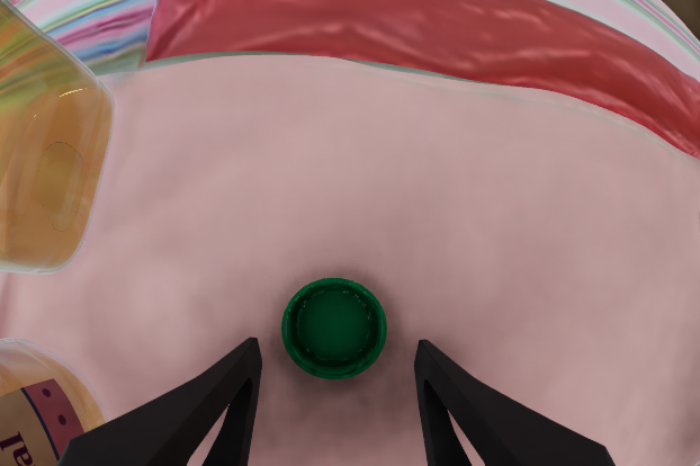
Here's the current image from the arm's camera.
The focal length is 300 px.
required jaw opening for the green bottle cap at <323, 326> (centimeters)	4.0
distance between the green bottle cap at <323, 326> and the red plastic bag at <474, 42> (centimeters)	16.7
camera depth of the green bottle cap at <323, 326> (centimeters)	11.9
